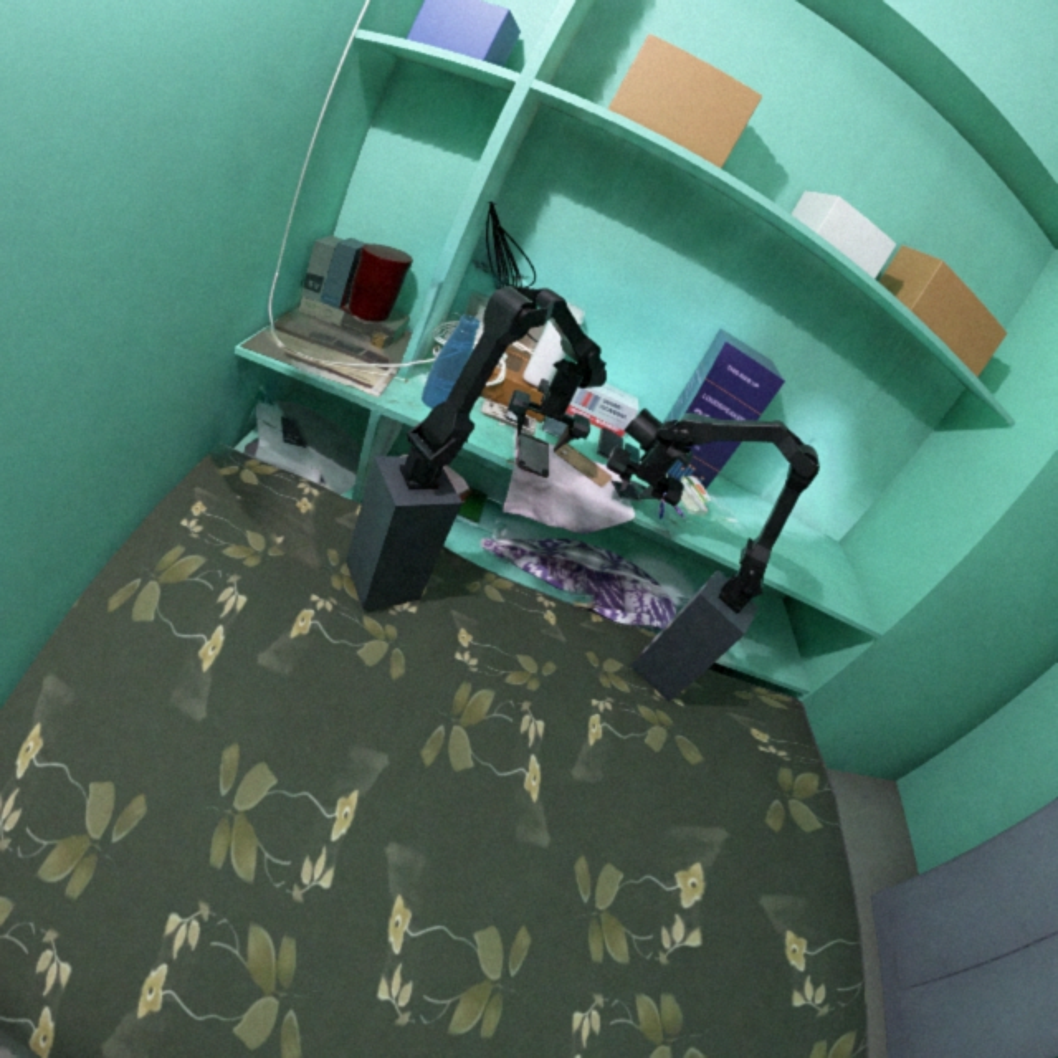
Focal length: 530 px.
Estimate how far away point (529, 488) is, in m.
1.218
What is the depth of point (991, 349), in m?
1.030
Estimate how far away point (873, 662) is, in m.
1.488
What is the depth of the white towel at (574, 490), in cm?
128.7
